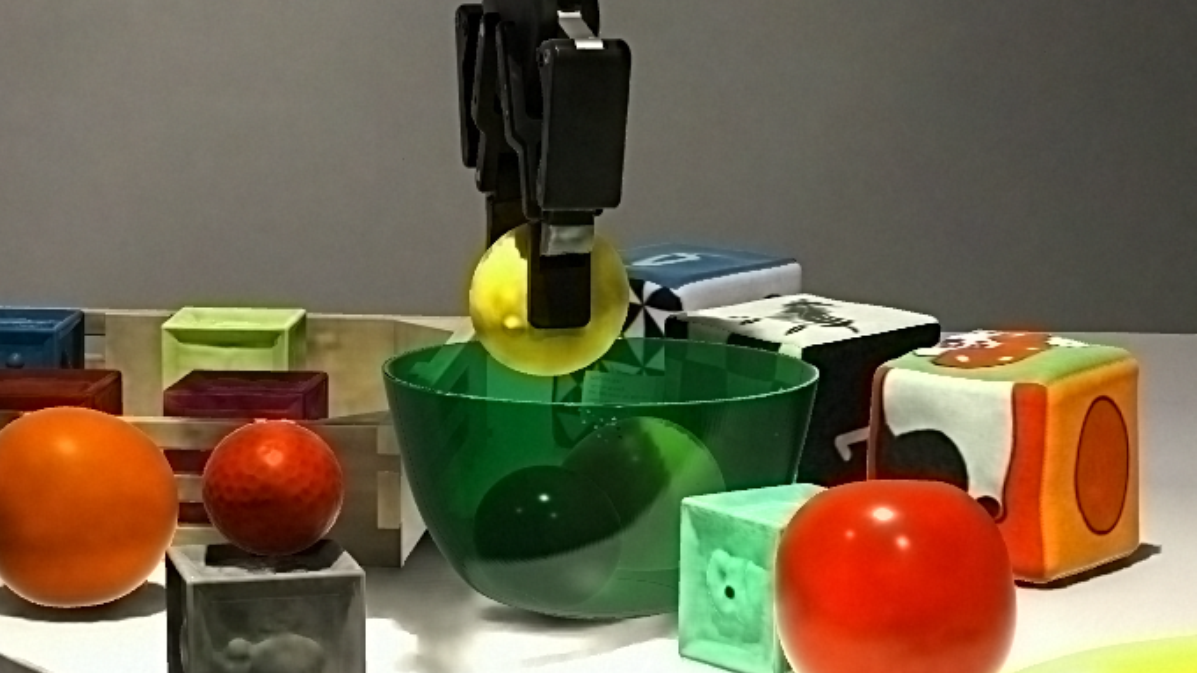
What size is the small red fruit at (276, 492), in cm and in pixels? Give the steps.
Actual size ≈ 4.2 cm
Edge pixels: (223, 439), (321, 537)
Size in the image = √((321 − 223)² + (537 − 439)²) = 139 px
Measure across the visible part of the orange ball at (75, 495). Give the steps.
Actual size ≈ 6.8 cm
Edge pixels: (75, 407), (75, 606)
Size in the image = 606 − 407 = 199 px
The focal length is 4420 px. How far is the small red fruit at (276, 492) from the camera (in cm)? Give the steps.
Depth = focal length × actual size / size in the image = 4420 × 4.2 / 139 = 133.6 cm
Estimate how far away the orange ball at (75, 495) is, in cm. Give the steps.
Depth = focal length × actual size / size in the image = 4420 × 6.8 / 199 = 151.0 cm
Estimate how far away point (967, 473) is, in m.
1.584
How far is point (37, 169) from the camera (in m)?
2.219
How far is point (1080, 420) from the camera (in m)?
1.582
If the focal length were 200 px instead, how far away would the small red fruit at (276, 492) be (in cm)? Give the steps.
Depth = focal length × actual size / size in the image = 200 × 4.2 / 139 = 6.0 cm
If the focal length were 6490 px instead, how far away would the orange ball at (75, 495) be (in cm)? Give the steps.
Depth = focal length × actual size / size in the image = 6490 × 6.8 / 199 = 221.8 cm
